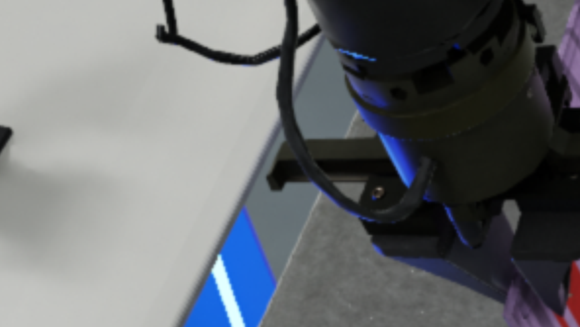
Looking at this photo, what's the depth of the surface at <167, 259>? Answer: about 644 mm
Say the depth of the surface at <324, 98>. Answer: about 1762 mm
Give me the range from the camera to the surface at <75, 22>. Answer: about 786 mm
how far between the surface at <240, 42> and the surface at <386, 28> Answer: about 414 mm
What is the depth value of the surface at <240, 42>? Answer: about 743 mm
